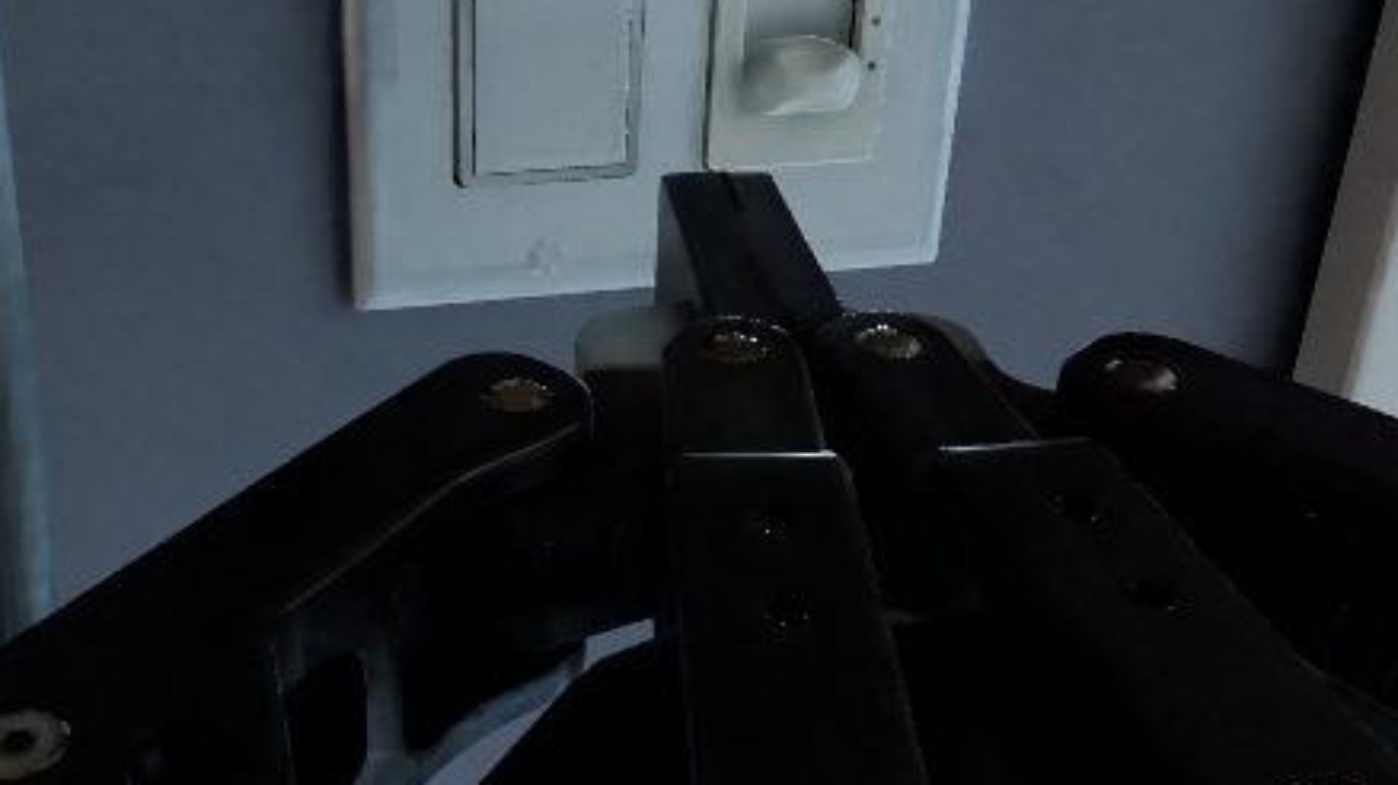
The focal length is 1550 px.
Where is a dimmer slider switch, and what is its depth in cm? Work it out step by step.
Position in the image: (767, 81)
Edges: (743, 77), (858, 70)
Size in pixels = sqrt((858 - 743)**2 + (77 - 70)**2) = 115 px
Actual size ~ 2.1 cm
Depth = focal length * actual size / size in pixels = 1550 * 2.1 / 115 = 28.3 cm
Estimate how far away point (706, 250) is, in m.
0.147
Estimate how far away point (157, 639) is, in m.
0.095
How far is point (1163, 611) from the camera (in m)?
0.088
